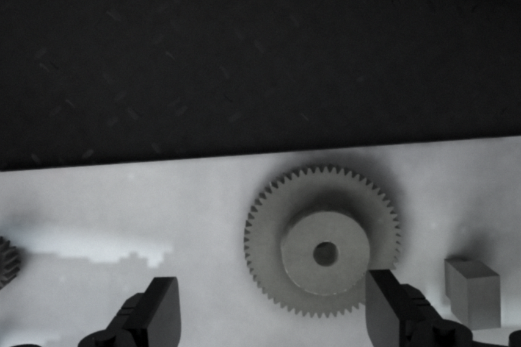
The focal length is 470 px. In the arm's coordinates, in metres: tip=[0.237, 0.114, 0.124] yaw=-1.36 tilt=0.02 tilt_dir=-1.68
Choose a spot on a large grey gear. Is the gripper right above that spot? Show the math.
Large grey gear: pixel (336, 275)
Where the gripper would land: (268, 262)
Error right in the image ≈ 0.025 m
Error up in the image ≈ -0.002 m
Image right, in the arm's axes = (cos(yaw), sin(yaw)) = (cos(-1.36), sin(-1.36)) = (0.209, -0.978)
Image up, in the arm's axes = (-sin(yaw), cos(yaw)) = (0.978, 0.209)
Move = error right · image right + error up · image up = 0.025 · (0.209, -0.978) + (-0.002) · (0.978, 0.209) = (0.003, -0.025) m
New position = tip + move = (0.237, 0.114) + (0.003, -0.025) = (0.240, 0.089) m
Length of the move = √(0.003² + (-0.025)²) = 0.025 m
Lined up (within 0.02 m)? 0.025 ≥ 0.02, so no
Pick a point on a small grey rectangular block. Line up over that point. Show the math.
Small grey rectangular block: pixel (480, 307)
Where the gripper would land: (268, 262)
Error right in the image ≈ 0.077 m
Error up in the image ≈ -0.014 m
Image right, in the arm's axes = (cos(yaw), sin(yaw)) = (cos(-1.36), sin(-1.36)) = (0.209, -0.978)
Image up, in the arm's axes = (-sin(yaw), cos(yaw)) = (0.978, 0.209)
Move = error right · image right + error up · image up = 0.077 · (0.209, -0.978) + (-0.014) · (0.978, 0.209) = (0.002, -0.078) m
New position = tip + move = (0.237, 0.114) + (0.002, -0.078) = (0.239, 0.036) m
Length of the move = √(0.002² + (-0.078)²) = 0.078 m
Already lined up (within 0.02 m)? 0.078 ≥ 0.02, so no
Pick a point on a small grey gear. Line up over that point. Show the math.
Small grey gear: pixel (2, 268)
Where the gripper would land: (268, 262)
Error right in the image ≈ -0.107 m
Error up in the image ≈ 0.002 m
Image right, in the arm's axes = (cos(yaw), sin(yaw)) = (cos(-1.36), sin(-1.36)) = (0.209, -0.978)
Image up, in the arm's axes = (-sin(yaw), cos(yaw)) = (0.978, 0.209)
Move = error right · image right + error up · image up = -0.107 · (0.209, -0.978) + 0.002 · (0.978, 0.209) = (-0.020, 0.105) m
New position = tip + move = (0.237, 0.114) + (-0.020, 0.105) = (0.217, 0.219) m
Length of the move = √((-0.020)² + 0.105²) = 0.107 m
Already lined up (within 0.02 m)? 0.107 ≥ 0.02, so no
